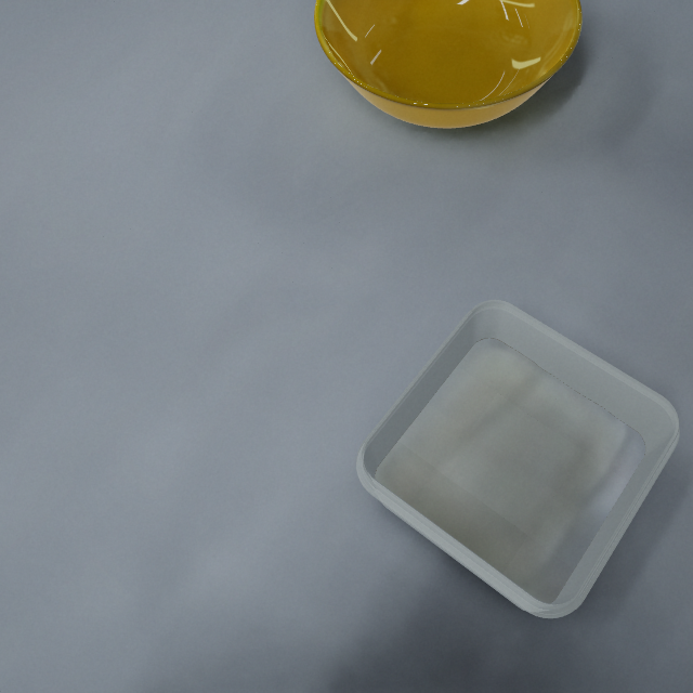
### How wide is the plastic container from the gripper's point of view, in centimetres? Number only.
9.7

